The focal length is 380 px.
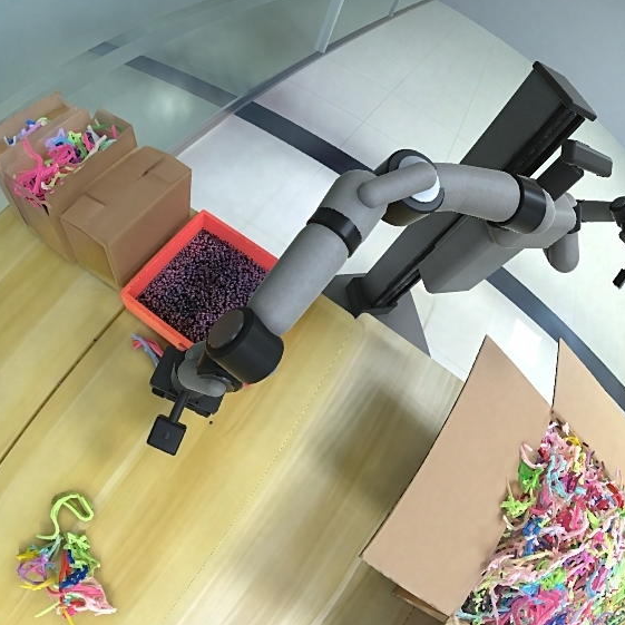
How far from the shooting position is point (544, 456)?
21.27 inches

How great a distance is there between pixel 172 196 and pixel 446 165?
44.4cm

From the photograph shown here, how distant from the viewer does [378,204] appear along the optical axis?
405 mm

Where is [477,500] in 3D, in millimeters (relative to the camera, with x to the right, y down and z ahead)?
(251, 275, 483)

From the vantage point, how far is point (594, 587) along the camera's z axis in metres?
0.40

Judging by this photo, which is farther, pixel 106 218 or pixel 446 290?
pixel 446 290

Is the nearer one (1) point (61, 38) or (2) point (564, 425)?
(2) point (564, 425)

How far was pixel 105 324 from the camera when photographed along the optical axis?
608mm

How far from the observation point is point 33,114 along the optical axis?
21.12 inches

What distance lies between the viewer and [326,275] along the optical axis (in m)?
0.40

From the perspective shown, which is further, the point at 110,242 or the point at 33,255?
the point at 33,255

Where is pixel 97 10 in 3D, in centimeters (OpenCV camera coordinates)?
(-59.6, -89.1, 73.0)

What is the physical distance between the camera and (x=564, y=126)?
0.58 m

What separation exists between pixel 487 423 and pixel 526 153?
1.736 feet

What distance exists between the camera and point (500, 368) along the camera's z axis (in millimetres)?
584

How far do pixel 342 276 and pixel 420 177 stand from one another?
1.05 m

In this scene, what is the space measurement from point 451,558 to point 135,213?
703mm
